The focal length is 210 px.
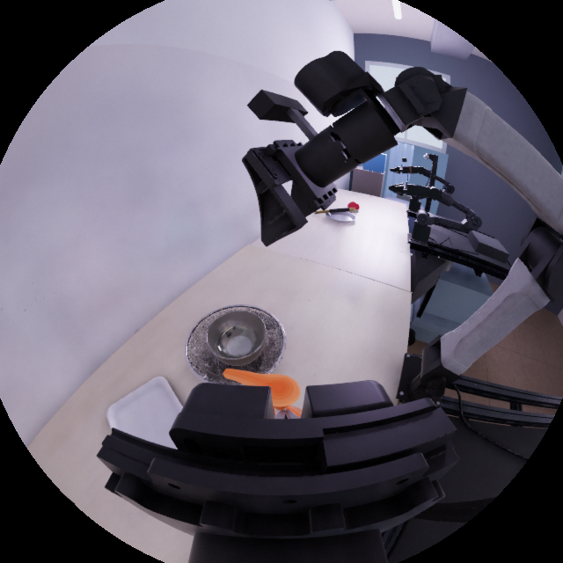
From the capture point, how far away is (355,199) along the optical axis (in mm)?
1578

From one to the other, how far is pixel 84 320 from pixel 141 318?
0.184 metres

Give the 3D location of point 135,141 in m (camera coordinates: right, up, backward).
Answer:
(-0.349, 0.337, -0.337)

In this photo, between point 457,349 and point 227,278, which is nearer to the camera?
point 457,349

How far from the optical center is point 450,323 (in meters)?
1.082

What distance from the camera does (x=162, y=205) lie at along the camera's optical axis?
1.592ft

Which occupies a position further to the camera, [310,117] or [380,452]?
[310,117]

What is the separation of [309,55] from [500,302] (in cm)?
149.2

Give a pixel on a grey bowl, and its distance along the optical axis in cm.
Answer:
[241,334], 48.2 cm

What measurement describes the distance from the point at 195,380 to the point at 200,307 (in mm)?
244

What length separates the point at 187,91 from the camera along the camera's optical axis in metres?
0.375

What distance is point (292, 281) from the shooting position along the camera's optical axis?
701 millimetres

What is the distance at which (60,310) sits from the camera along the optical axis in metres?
0.285

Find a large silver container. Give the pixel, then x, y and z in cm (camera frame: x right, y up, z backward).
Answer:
(271, 325), at (-2.3, -10.1, -47.9)

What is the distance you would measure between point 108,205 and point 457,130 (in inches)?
23.87

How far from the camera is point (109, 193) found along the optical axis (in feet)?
1.106

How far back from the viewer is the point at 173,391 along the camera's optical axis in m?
0.385

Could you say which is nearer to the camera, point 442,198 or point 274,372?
point 274,372

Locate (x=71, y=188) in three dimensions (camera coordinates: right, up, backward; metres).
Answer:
(-0.438, 0.194, -0.248)
